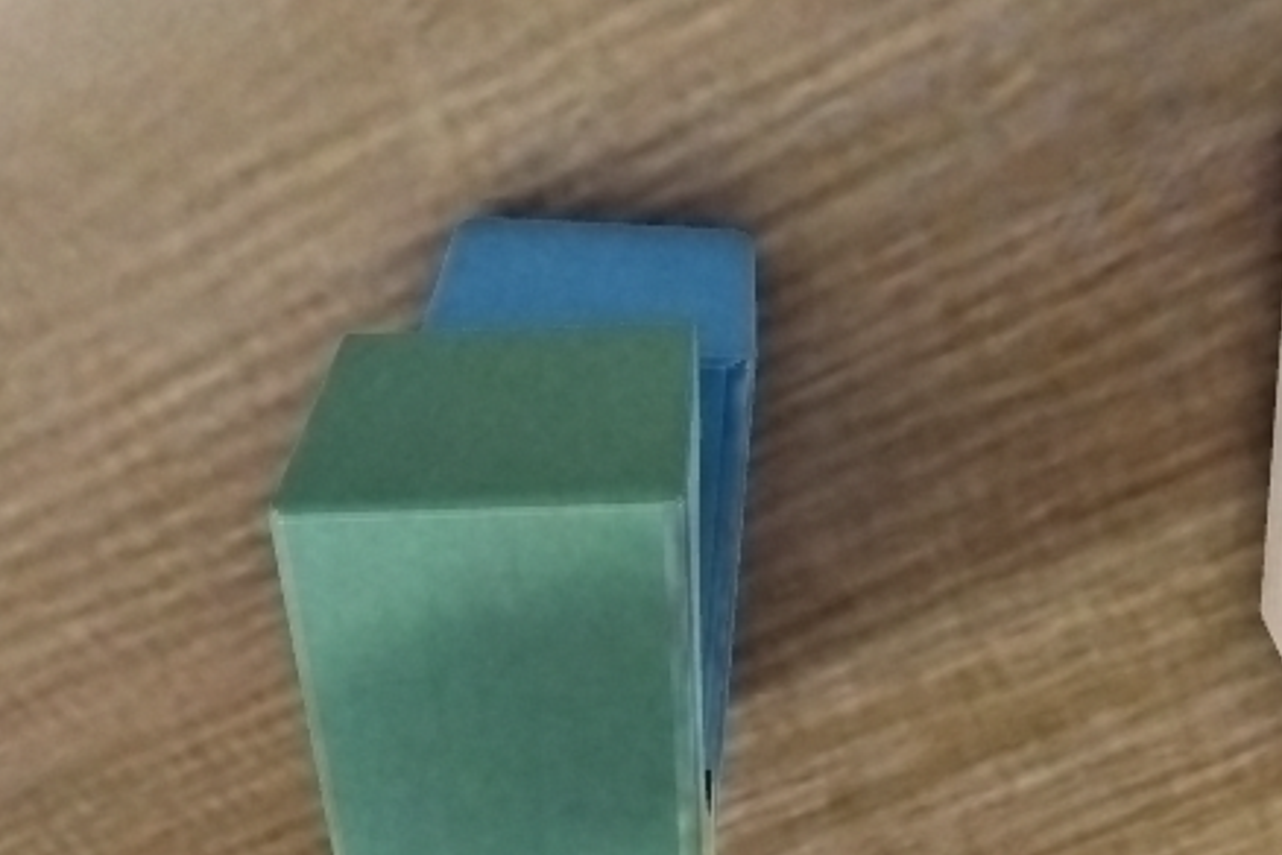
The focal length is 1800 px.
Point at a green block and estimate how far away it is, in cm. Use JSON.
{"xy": [560, 551], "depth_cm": 12.9}
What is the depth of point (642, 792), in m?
0.141
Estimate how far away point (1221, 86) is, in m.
0.171
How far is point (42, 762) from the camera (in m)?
0.216
